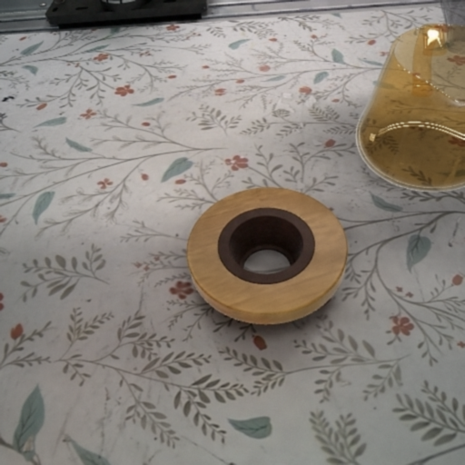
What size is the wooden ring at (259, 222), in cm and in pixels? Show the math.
Real span ≈ 9.8 cm
Opposite edges: (187, 255), (347, 255)
Span in pixels = 347 - 187 = 160 px
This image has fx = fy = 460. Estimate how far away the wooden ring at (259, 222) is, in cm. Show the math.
Depth = focal length * real span / span in pixels = 460 * 9.8 / 160 = 28.2 cm
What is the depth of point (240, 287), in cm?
26.5
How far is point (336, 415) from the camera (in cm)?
24.2
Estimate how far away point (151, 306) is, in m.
0.295
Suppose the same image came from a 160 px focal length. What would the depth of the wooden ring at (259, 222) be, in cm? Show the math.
Depth = focal length * real span / span in pixels = 160 * 9.8 / 160 = 9.8 cm
